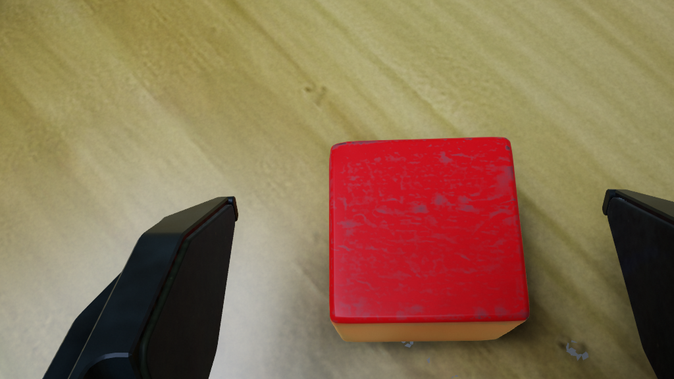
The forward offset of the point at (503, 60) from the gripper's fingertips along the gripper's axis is 7 centimeters.
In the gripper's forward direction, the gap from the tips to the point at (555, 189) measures 4 centimeters.
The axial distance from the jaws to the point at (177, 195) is 4 centimeters.
